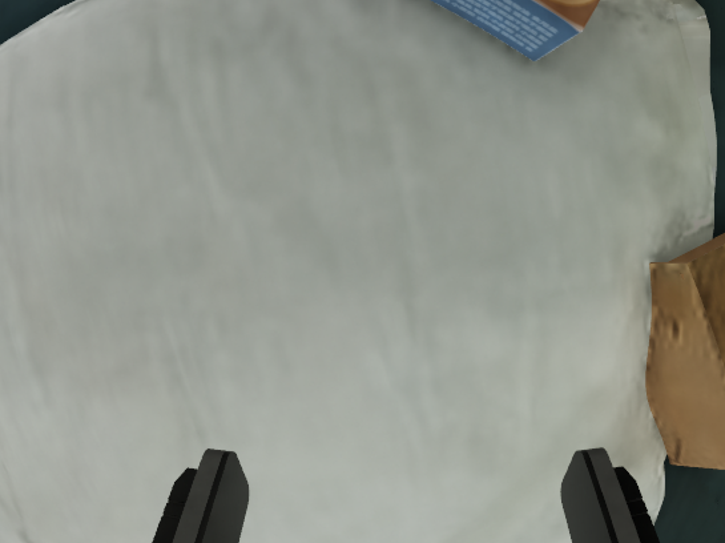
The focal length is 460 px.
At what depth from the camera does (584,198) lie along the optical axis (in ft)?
0.675

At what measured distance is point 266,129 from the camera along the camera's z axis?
198mm

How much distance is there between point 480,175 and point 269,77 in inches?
4.18

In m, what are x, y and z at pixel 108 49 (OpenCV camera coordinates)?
(-0.128, -0.106, 0.188)

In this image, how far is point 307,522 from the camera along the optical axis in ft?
0.765

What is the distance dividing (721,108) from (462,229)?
180 millimetres

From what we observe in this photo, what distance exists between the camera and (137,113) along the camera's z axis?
19.4 centimetres

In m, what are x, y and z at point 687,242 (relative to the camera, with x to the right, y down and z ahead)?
(0.178, -0.013, 0.212)

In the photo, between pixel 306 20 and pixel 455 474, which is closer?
pixel 306 20

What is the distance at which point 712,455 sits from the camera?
0.195 metres

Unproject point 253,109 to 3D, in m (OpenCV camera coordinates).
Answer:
(-0.050, -0.072, 0.196)

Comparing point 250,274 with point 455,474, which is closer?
point 250,274

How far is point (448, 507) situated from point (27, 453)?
0.846 feet

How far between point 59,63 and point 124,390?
17.3 centimetres

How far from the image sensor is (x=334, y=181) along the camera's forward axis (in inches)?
7.96

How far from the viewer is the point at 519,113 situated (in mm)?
199

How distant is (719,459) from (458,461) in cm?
15.2

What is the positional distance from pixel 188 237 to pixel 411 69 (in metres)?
0.128

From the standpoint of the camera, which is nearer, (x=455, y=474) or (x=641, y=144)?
(x=641, y=144)

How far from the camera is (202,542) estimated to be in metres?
0.083

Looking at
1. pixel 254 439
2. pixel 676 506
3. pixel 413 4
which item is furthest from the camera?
pixel 676 506

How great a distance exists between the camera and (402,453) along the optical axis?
0.226 meters

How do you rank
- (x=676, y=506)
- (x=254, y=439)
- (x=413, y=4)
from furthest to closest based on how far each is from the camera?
(x=676, y=506) > (x=254, y=439) > (x=413, y=4)
